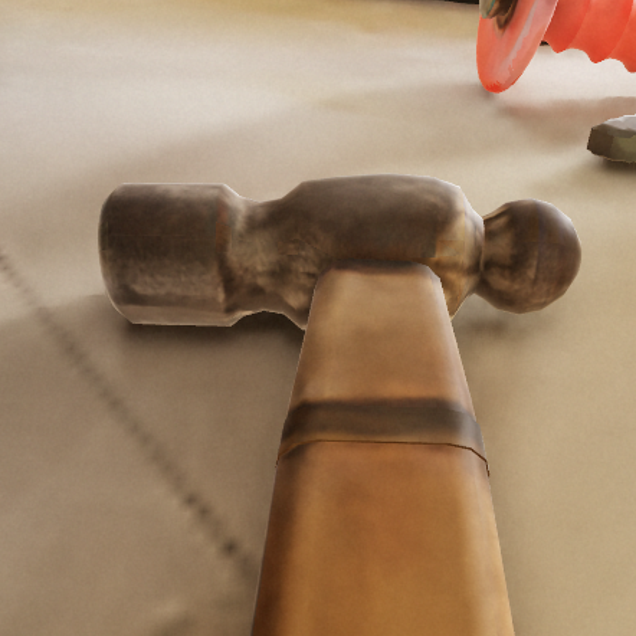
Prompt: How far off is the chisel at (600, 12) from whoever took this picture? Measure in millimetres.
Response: approx. 294 millimetres

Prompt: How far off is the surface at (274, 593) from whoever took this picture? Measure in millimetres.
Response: approx. 84 millimetres

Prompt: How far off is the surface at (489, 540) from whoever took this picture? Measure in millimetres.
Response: approx. 91 millimetres

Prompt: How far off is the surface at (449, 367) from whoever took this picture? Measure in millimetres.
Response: approx. 119 millimetres

